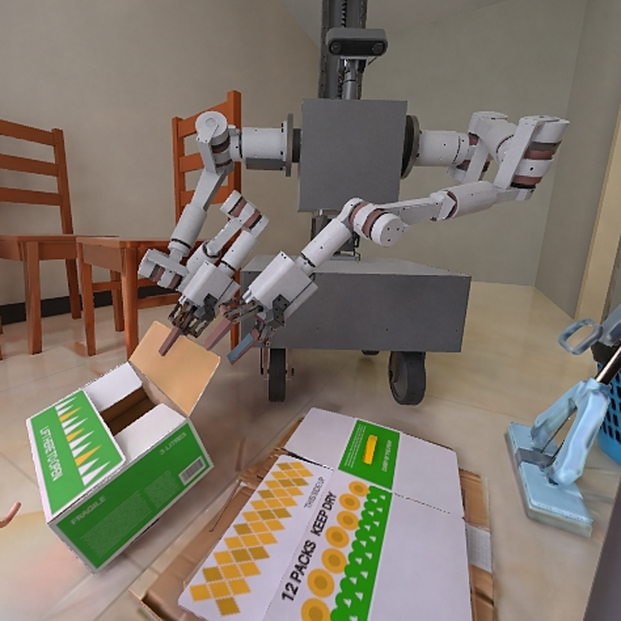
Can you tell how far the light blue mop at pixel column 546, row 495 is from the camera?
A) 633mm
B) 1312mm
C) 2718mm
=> A)
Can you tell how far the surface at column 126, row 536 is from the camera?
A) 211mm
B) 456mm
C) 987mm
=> B)
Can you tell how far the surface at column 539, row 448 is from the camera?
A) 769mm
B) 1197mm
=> A)
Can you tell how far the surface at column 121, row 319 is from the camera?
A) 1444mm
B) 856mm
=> A)
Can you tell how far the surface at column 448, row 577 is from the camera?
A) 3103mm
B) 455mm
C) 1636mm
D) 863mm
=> B)
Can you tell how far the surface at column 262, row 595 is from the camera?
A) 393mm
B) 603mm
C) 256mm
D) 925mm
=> A)
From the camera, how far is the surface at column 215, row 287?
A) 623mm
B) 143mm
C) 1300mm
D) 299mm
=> A)
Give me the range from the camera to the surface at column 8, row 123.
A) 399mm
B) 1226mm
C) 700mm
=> B)
